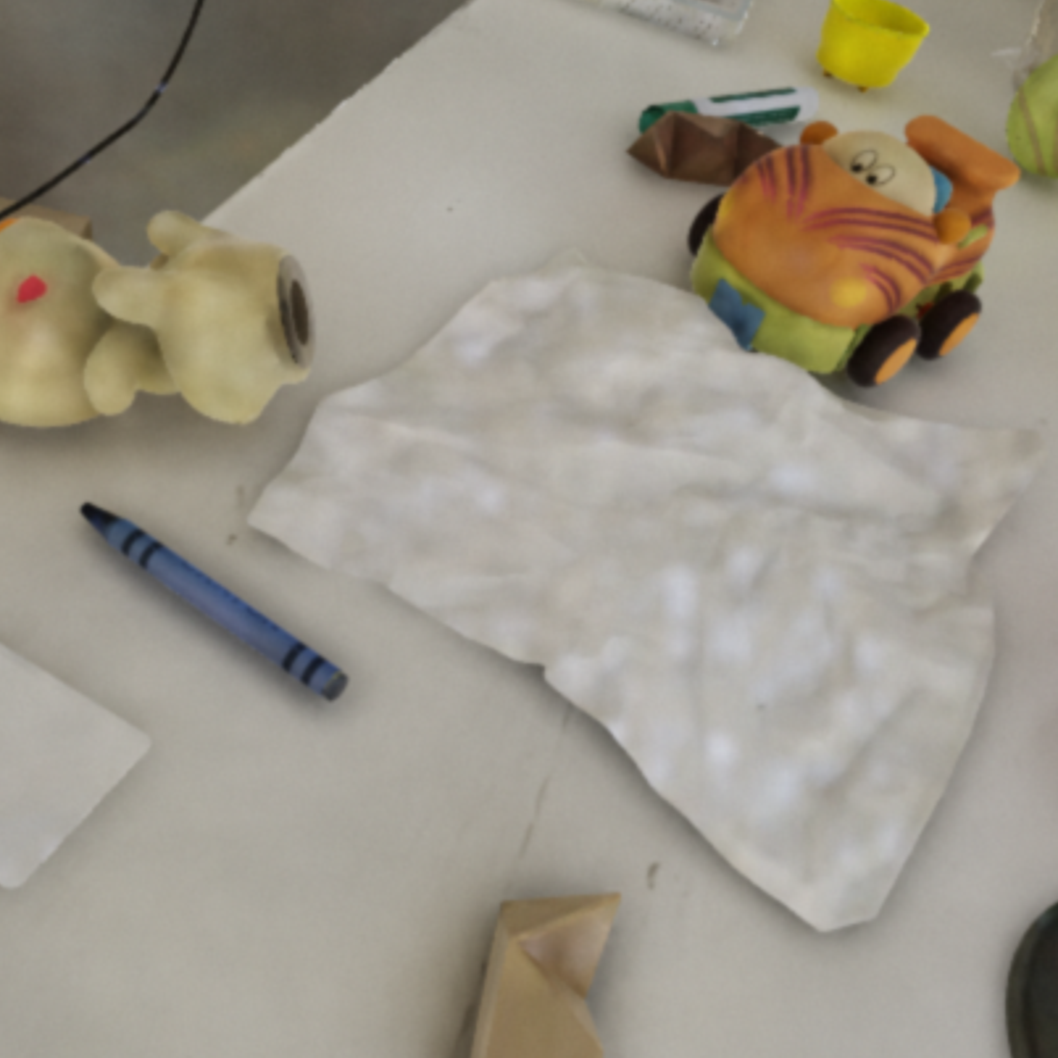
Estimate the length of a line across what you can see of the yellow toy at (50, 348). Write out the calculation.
Real size ≈ 5.1 cm
Endpoints: (47, 221), (52, 425)
Apparent size = √((52 − 47)² + (425 − 221)²) = 204 px
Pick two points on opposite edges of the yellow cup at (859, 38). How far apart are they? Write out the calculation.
Real size ≈ 5.3 cm
Endpoints: (823, 23), (909, 60)
Apparent size = √((909 − 823)² + (60 − 23)²) = 94 px
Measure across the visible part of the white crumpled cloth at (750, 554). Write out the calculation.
Real size ≈ 19.9 cm
Endpoints: (438, 331), (976, 715)
Apparent size = √((976 − 438)² + (715 − 331)²) = 661 px
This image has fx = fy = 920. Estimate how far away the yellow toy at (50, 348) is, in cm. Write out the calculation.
Depth = focal length × real size / apparent size = 920 × 5.1 / 204 = 23.0 cm
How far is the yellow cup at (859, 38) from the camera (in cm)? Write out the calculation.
Depth = focal length × real size / apparent size = 920 × 5.3 / 94 = 51.9 cm
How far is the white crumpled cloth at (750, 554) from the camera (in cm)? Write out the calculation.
Depth = focal length × real size / apparent size = 920 × 19.9 / 661 = 27.7 cm
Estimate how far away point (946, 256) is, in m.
0.333
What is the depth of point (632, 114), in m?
0.463
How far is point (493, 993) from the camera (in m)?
0.169
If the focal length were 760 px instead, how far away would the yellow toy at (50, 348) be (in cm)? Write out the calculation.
Depth = focal length × real size / apparent size = 760 × 5.1 / 204 = 19.0 cm
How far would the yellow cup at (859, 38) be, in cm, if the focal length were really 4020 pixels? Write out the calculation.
Depth = focal length × real size / apparent size = 4020 × 5.3 / 94 = 226.7 cm
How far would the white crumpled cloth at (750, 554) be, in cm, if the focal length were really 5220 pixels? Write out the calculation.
Depth = focal length × real size / apparent size = 5220 × 19.9 / 661 = 157.2 cm
